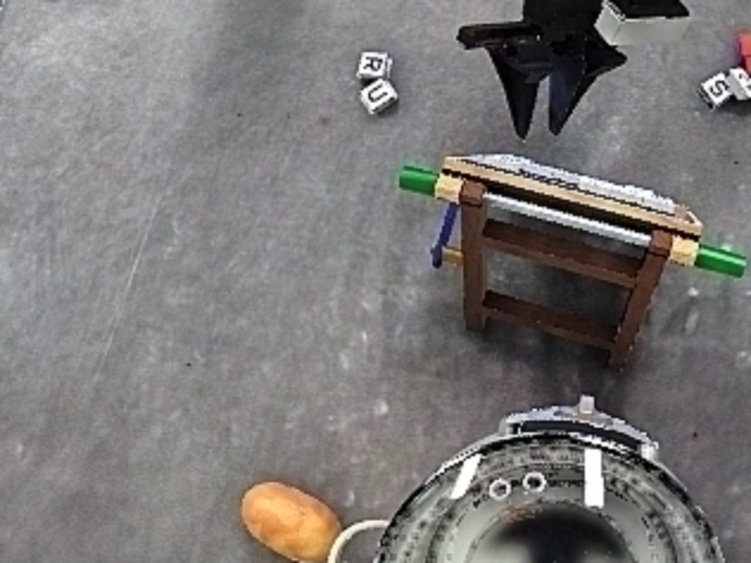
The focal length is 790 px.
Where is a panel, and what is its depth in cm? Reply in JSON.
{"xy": [652, 207], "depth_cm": 50.6}
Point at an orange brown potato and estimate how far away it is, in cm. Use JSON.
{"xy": [279, 526], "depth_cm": 58.8}
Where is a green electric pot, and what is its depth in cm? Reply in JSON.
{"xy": [621, 433], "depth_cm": 51.0}
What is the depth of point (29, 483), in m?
0.686
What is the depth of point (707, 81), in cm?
66.0
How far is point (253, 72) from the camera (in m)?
0.737
